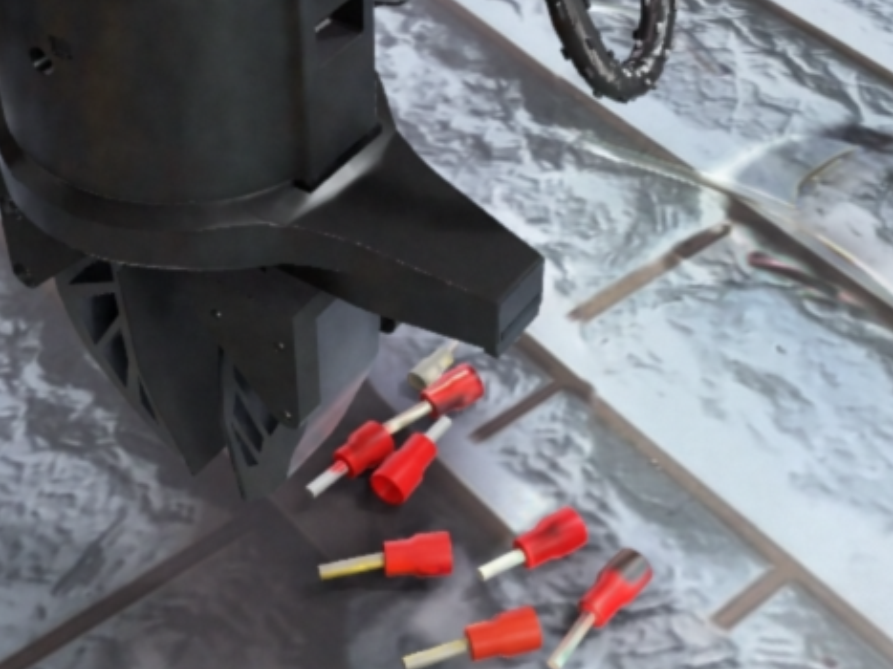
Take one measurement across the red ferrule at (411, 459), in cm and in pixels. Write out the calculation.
Actual span ≈ 2.8 cm
Opposite edges: (380, 497), (447, 417)
Span in pixels = √((447 - 380)² + (497 - 417)²) = 104 px
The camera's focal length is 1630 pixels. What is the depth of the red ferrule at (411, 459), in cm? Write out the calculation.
Depth = focal length × actual span / span in pixels = 1630 × 2.8 / 104 = 43.9 cm
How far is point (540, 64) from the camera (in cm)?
56.4
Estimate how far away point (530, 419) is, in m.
0.44
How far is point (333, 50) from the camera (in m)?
0.28
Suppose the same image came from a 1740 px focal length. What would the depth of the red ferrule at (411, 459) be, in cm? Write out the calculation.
Depth = focal length × actual span / span in pixels = 1740 × 2.8 / 104 = 46.8 cm
